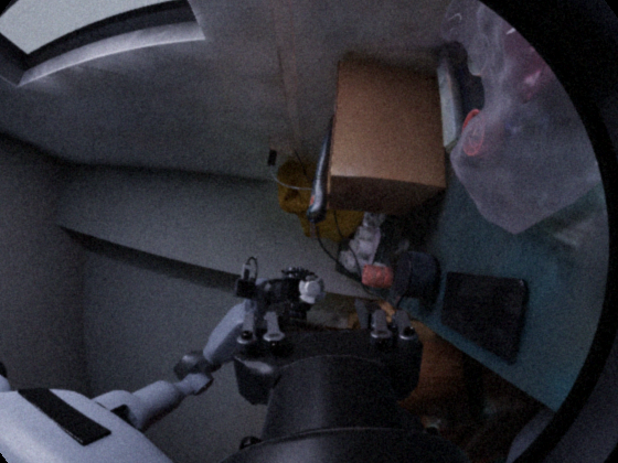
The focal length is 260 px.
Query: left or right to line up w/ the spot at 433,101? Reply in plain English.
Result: Easy: right.
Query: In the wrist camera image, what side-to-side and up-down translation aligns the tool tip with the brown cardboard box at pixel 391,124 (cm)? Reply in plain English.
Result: 11.5 cm right and 23.0 cm up in the gripper frame.
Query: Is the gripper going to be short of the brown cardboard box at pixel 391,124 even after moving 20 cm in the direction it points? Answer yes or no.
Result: no
